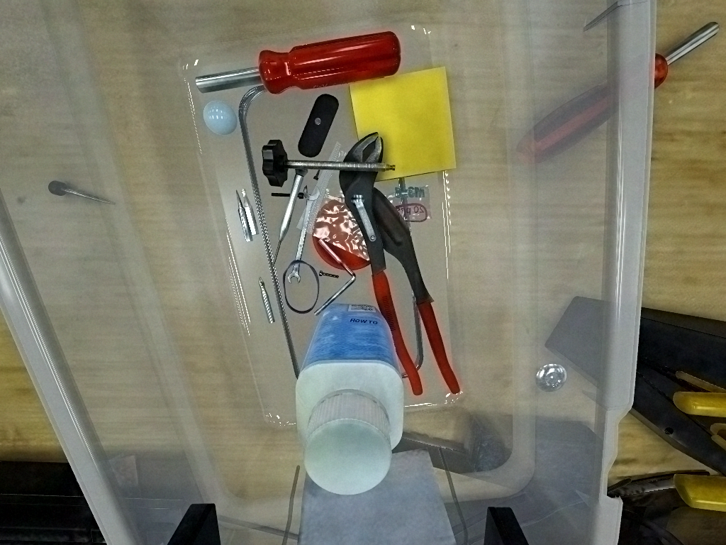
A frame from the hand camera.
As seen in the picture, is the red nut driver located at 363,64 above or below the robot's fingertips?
Above.
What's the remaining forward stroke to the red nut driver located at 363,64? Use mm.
153 millimeters.
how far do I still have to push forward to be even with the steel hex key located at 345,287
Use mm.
161 millimeters.
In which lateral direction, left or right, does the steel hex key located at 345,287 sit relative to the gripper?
Left.
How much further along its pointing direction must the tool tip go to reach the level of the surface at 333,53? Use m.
0.146 meters.
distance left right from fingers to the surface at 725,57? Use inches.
Right by 11.9 inches.
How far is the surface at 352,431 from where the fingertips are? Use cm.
2.1 centimeters.
